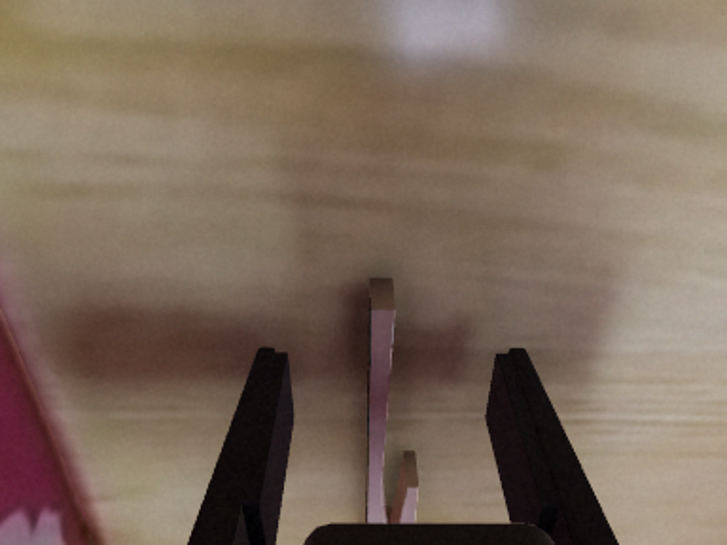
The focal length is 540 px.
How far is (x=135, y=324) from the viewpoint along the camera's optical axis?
0.474 ft

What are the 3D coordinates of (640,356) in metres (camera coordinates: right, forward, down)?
(0.078, 0.151, 0.024)

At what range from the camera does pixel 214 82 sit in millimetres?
110

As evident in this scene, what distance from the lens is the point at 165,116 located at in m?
0.114

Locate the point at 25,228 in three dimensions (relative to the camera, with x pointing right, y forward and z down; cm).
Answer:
(-8.0, 12.9, -1.1)

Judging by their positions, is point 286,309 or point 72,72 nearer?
point 72,72

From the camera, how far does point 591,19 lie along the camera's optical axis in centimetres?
10.4

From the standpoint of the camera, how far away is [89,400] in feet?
0.525

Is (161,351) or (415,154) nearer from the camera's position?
(415,154)

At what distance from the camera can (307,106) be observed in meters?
0.113

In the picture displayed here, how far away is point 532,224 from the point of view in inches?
5.05

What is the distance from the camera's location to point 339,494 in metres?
0.185

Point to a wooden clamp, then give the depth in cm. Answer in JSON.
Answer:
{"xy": [379, 296], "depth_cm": 13.0}

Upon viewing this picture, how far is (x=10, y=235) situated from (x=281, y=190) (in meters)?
0.066

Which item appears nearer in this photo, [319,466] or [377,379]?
[377,379]

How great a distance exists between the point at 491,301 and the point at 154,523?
0.145 metres

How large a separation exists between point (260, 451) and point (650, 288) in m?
0.104

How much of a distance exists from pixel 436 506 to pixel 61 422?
0.409 feet
